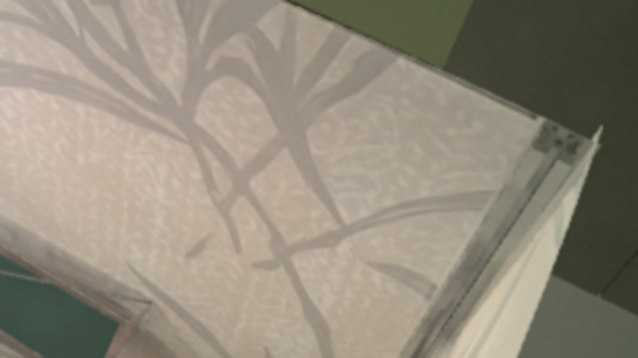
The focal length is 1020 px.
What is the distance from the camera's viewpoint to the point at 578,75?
2251 millimetres

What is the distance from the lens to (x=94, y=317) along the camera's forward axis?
1235 mm

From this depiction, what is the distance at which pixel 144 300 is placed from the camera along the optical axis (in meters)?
1.21

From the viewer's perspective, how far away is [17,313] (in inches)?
48.27

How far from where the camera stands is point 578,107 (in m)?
2.31

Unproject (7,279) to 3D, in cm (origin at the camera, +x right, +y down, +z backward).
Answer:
(-39.0, 12.6, -124.3)

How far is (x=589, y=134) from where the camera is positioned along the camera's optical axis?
92.55 inches

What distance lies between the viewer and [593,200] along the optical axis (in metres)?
2.49

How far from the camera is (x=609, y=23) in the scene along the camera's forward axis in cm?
213.1

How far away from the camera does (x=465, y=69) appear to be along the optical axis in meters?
2.37
